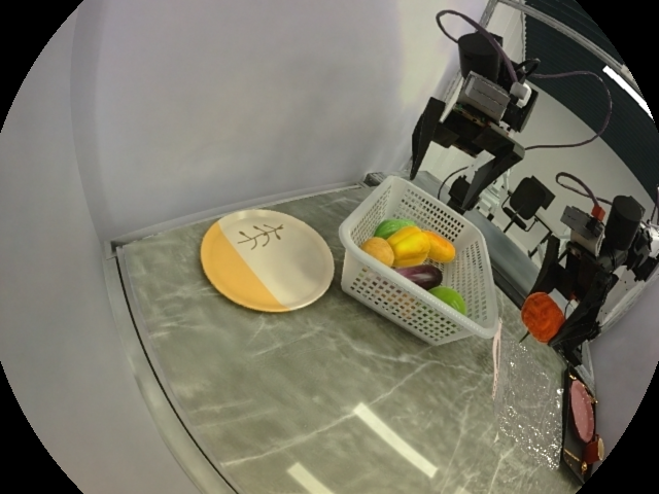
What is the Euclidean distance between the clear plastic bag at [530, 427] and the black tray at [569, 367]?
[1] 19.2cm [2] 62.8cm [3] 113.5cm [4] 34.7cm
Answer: 4
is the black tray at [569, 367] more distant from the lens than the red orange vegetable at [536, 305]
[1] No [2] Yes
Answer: 2
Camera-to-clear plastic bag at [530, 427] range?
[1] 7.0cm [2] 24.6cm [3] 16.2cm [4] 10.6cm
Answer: 2
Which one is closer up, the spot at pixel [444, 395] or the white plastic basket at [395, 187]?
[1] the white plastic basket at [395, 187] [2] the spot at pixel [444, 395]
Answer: 2
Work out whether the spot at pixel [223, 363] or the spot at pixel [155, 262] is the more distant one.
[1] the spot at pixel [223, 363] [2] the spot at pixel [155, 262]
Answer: 2
